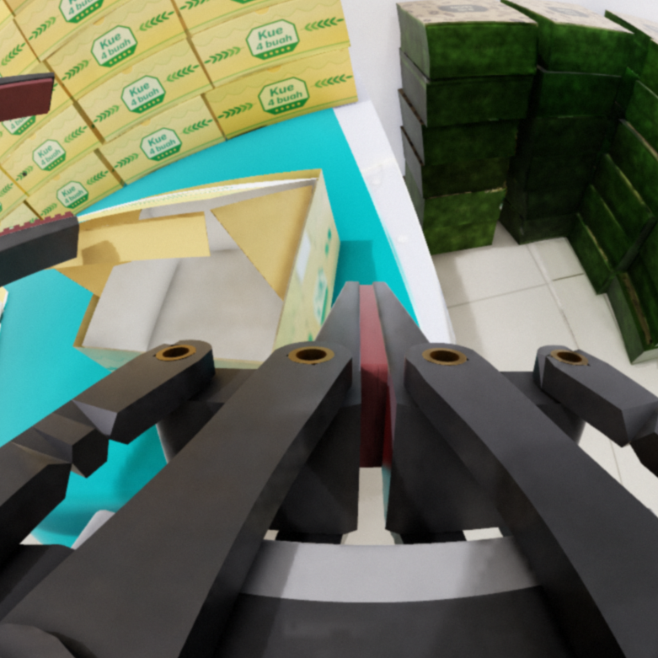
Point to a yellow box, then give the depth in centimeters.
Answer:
[254, 96], 32.8 centimeters

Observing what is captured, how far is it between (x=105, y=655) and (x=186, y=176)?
0.416m

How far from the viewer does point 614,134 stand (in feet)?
1.217

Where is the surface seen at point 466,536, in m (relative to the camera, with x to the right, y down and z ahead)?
(0.191, 0.289, 0.425)

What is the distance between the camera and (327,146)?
317 millimetres

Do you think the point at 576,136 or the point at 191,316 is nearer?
the point at 191,316

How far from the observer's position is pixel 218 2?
0.762 feet

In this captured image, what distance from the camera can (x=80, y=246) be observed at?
124mm

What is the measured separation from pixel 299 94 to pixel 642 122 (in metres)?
0.464

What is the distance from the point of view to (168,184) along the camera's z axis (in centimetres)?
35.8

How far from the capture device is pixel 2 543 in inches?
0.66

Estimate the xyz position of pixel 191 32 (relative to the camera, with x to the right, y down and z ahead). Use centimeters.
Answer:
(-13.6, -28.9, 25.4)

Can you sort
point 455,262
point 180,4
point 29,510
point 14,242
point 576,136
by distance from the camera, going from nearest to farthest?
1. point 29,510
2. point 14,242
3. point 180,4
4. point 576,136
5. point 455,262

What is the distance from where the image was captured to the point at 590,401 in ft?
0.114

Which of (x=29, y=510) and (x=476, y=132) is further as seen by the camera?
(x=476, y=132)

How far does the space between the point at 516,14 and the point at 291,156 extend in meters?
0.319

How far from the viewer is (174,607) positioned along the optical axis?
0.014 meters

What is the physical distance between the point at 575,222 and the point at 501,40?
408mm
